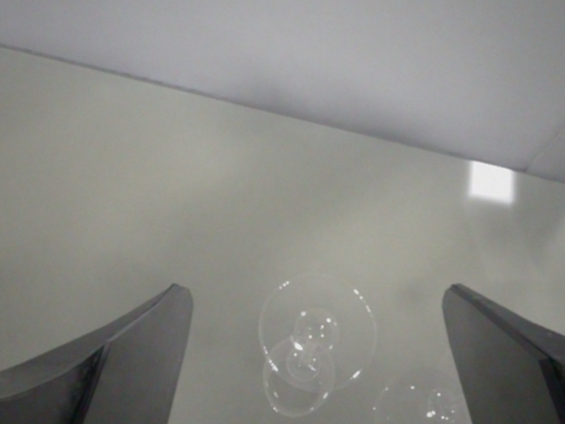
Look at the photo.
| the tall clear wine glass @ x=337, y=325 depth | 20.9 cm |
| the surface at x=533, y=281 depth value | 42.7 cm |
| the surface at x=346, y=2 or the surface at x=185, y=188 in front | the surface at x=346, y=2 |
| distance from camera to the surface at x=192, y=140 | 49.9 cm |
| measured depth of the surface at x=440, y=15 | 38.4 cm |
